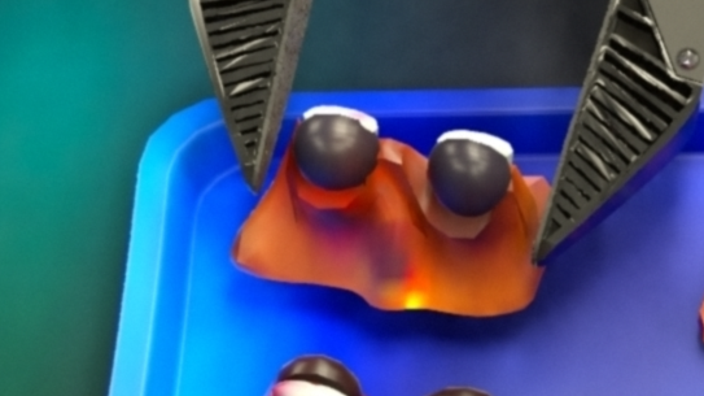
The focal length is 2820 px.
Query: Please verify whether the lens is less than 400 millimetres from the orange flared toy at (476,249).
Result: no
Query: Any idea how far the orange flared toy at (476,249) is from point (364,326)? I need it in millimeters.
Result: about 42 millimetres
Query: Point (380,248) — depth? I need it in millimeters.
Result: about 671 millimetres
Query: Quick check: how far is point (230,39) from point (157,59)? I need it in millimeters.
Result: about 95 millimetres
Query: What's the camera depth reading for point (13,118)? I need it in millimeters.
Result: about 752 millimetres
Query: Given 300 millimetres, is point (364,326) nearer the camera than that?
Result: no
